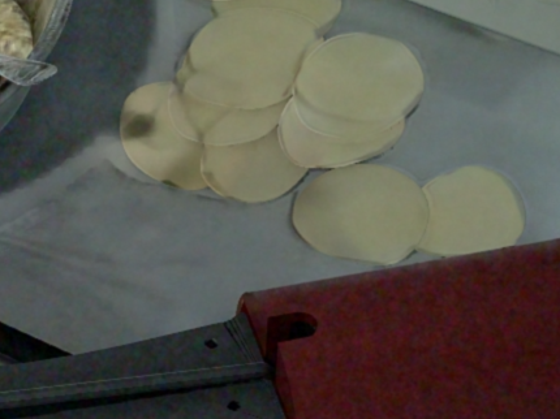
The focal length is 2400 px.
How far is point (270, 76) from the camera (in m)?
1.221
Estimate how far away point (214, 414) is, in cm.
68.3
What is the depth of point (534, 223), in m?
1.148
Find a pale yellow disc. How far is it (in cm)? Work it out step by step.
Pixel: (390, 211)
Edges: (302, 192), (424, 233)
Size in pixels = √((424 − 302)² + (233 − 192)²) = 129 px
Actual size ≈ 6.4 cm
Distance = focal length × actual size / size in pixels = 2400 × 6.4 / 129 = 119.1 cm
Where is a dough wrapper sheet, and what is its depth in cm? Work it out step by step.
Pixel: (244, 128)
Edges: (168, 99), (276, 126)
Size in pixels = √((276 − 168)² + (126 − 99)²) = 111 px
Actual size ≈ 5.7 cm
Distance = focal length × actual size / size in pixels = 2400 × 5.7 / 111 = 123.2 cm
